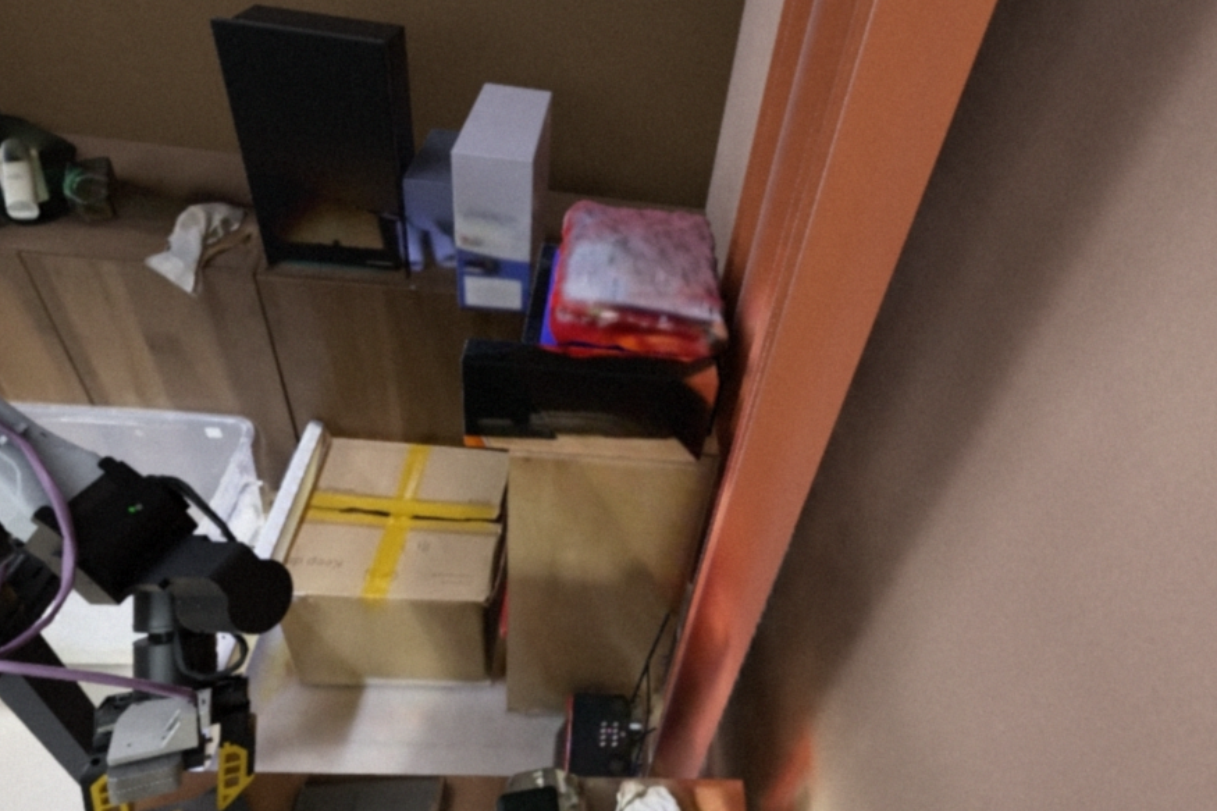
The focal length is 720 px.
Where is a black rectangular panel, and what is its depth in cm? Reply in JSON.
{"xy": [340, 209], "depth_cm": 123.8}
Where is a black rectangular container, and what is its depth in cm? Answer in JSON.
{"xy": [664, 399], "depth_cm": 91.2}
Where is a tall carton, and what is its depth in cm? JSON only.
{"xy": [498, 277], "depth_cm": 124.8}
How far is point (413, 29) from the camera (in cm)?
147.4
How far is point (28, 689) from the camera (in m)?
0.79
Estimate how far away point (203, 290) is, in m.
1.30
